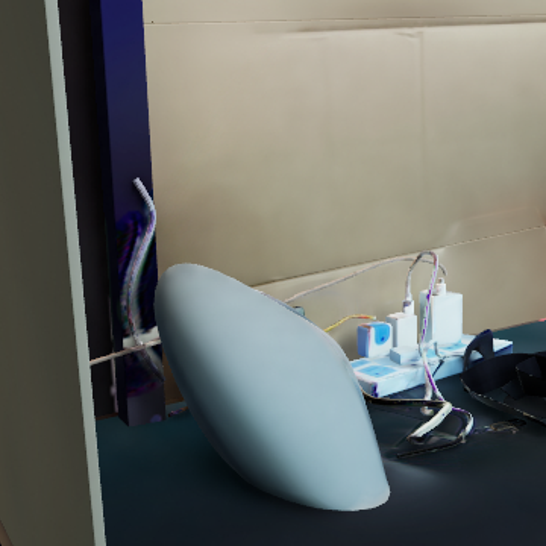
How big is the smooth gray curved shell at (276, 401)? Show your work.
True size ≈ 23.9 cm
Endpoints: (210, 268), (330, 509)
Apparent size = sqrt((330 - 210)^2 + (509 - 268)^2) = 269 px
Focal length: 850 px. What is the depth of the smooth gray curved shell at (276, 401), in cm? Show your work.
Depth = focal length * true size / apparent size = 850 * 23.9 / 269 = 75.5 cm
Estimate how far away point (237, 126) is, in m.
0.93
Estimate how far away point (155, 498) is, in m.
0.72
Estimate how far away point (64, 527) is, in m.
0.49
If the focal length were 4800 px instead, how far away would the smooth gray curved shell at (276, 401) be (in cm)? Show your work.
Depth = focal length * true size / apparent size = 4800 * 23.9 / 269 = 426.5 cm
